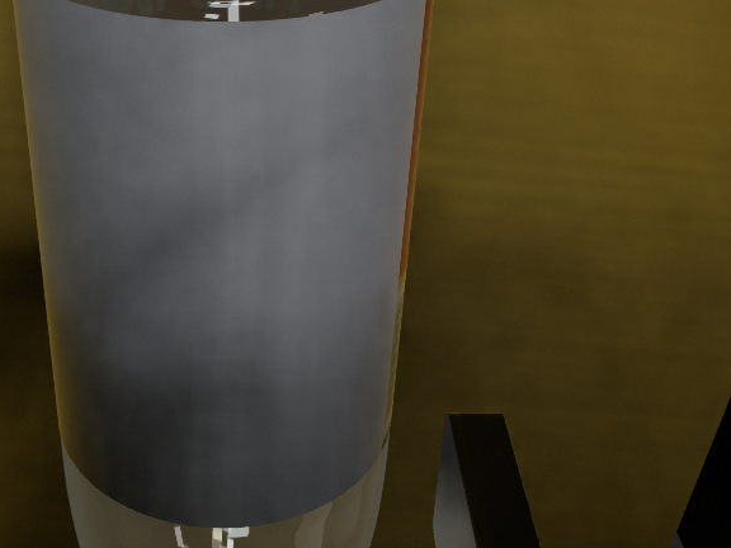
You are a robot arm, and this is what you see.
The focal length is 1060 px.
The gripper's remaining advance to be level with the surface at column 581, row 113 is 8.6cm.
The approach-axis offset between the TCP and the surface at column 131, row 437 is 2.4cm.
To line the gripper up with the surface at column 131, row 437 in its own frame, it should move 1.3cm left and 2.1cm down.
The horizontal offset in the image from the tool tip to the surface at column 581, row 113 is 7.1cm right.
